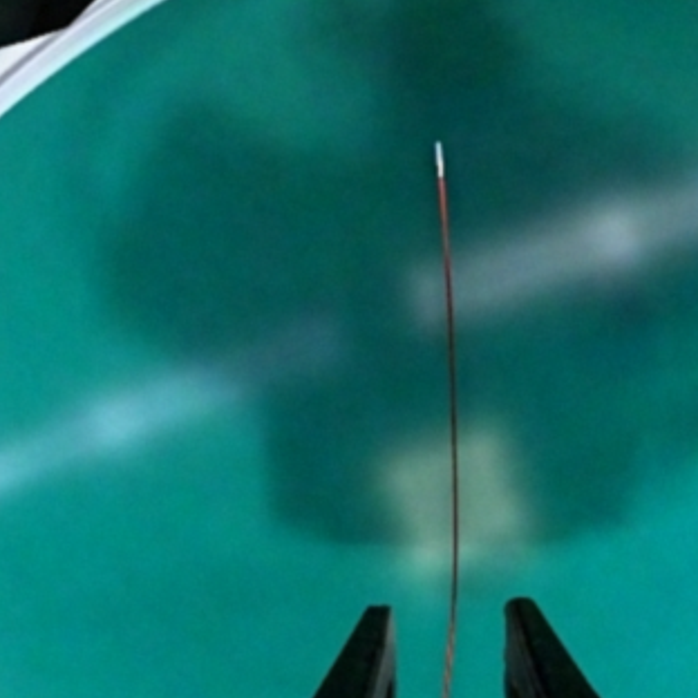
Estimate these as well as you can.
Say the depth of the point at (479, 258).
131 millimetres
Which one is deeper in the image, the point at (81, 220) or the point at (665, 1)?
The point at (81, 220)
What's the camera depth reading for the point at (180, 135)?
144 millimetres
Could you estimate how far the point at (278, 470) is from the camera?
148 millimetres
